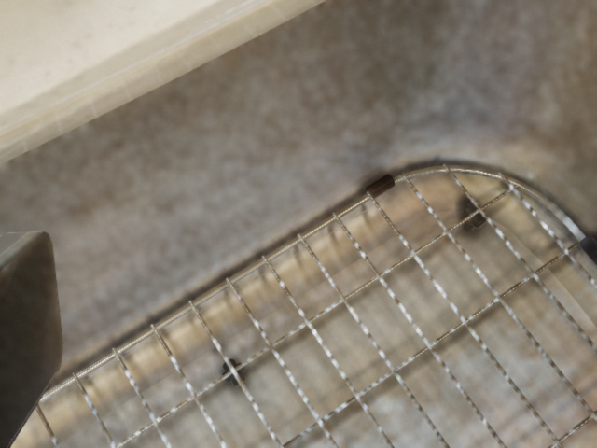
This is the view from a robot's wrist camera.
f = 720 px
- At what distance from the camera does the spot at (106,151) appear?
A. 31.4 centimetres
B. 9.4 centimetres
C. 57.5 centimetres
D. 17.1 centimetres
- A
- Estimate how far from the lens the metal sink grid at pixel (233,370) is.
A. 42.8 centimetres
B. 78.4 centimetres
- A
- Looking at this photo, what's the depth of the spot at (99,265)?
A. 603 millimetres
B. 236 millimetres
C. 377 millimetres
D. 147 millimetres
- C
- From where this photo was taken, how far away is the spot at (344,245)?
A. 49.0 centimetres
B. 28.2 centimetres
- A
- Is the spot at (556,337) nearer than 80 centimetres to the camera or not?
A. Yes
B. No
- A
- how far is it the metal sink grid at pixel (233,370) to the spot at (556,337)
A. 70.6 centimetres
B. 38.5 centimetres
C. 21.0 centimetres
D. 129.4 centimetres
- C
